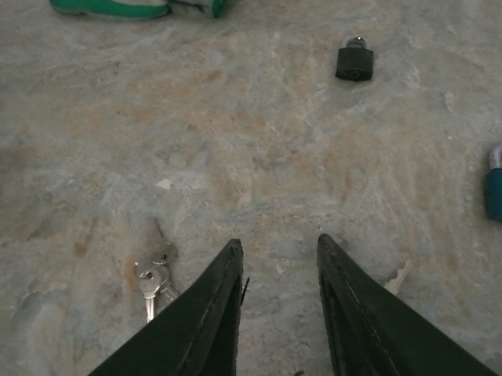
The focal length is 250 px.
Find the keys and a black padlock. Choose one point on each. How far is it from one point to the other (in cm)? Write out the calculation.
Keys: at (156, 284), depth: about 16.0 cm
Black padlock: at (353, 70), depth: about 21.3 cm
Offset in the image plane: about 22.0 cm
Depth offset = 21.3 - 16.0 = 5.3 cm
Total distance = sqrt(offset in the image plane^2 + depth offset^2) = sqrt(22.0^2 + 5.3^2) = 22.6 cm
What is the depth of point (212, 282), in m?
0.07
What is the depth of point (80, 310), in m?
0.16
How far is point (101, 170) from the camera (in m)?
0.20
